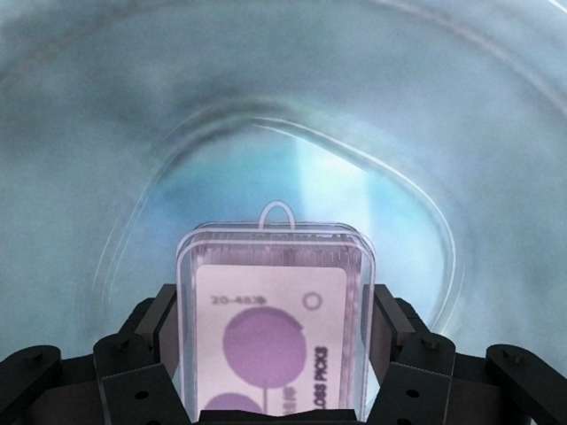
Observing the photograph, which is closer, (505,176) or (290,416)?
(290,416)

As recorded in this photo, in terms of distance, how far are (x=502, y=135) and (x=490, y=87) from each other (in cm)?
2.5

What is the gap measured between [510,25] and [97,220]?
16.8 cm

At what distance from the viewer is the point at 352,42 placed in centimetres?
13.4

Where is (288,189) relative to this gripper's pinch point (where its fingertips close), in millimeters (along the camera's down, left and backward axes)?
(-45, -5, -41)

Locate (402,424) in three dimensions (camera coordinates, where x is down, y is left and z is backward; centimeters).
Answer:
(3.7, -2.1, -7.6)

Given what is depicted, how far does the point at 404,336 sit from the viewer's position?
11.8 cm

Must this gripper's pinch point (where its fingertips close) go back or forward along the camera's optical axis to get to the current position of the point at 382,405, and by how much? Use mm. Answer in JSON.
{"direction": "back", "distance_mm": 75}

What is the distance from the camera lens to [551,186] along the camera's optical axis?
144 millimetres

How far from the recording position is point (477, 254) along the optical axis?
0.656 feet

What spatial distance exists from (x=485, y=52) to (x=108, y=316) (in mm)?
188

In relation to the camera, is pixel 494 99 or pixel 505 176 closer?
pixel 494 99

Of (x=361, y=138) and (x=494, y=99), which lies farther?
(x=361, y=138)

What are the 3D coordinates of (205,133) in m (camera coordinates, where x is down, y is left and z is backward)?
(-0.034, 0.034, -0.189)

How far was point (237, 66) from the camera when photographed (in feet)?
0.54

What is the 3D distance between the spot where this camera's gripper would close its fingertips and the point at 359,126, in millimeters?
85

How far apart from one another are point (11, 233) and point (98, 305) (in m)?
0.06

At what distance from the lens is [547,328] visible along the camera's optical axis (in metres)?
0.17

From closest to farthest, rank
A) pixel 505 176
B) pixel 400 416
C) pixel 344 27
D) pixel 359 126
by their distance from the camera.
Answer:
pixel 400 416
pixel 344 27
pixel 505 176
pixel 359 126

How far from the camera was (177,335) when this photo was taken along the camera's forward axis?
139 mm

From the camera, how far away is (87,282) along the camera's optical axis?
0.665 ft

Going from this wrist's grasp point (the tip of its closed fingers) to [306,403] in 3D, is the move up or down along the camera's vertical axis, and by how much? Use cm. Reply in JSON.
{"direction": "down", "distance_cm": 2.8}

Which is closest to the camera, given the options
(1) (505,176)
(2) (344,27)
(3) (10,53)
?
(3) (10,53)

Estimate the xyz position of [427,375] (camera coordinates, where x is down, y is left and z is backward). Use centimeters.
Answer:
(3.3, -2.9, -8.8)

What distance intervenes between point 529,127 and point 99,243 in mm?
176

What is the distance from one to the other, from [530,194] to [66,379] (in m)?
0.16

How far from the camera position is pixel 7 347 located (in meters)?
0.17
